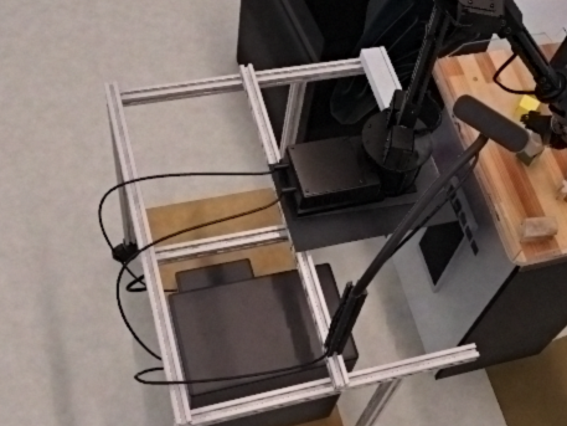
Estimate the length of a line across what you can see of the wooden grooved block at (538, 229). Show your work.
Physical size ≈ 5.7 cm
Edge pixels: (520, 231), (558, 227)
Apparent size = sqrt((558 - 520)^2 + (231 - 227)^2) = 38 px
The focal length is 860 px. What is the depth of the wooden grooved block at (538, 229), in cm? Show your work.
Depth = focal length * physical size / apparent size = 860 * 5.7 / 38 = 129.0 cm
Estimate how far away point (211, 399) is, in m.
1.228
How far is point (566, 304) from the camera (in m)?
1.564
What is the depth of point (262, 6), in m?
1.780
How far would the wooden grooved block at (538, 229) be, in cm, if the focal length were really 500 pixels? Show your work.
Depth = focal length * physical size / apparent size = 500 * 5.7 / 38 = 75.0 cm
